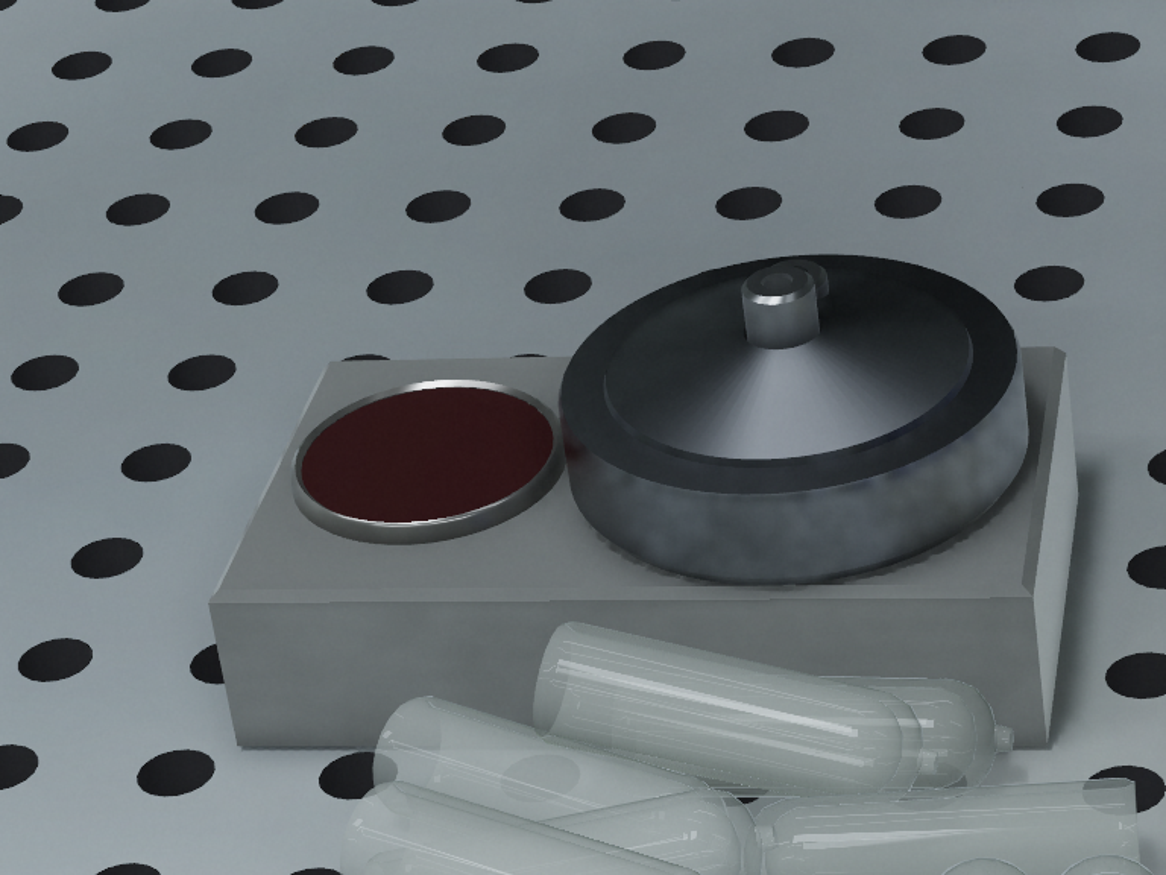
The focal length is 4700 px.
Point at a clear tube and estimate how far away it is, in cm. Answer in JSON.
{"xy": [790, 708], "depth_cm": 56.0}
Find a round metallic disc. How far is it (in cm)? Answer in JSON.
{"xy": [811, 468], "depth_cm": 57.4}
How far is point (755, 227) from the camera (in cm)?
70.7
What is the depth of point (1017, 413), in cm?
58.8
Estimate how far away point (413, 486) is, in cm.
60.6
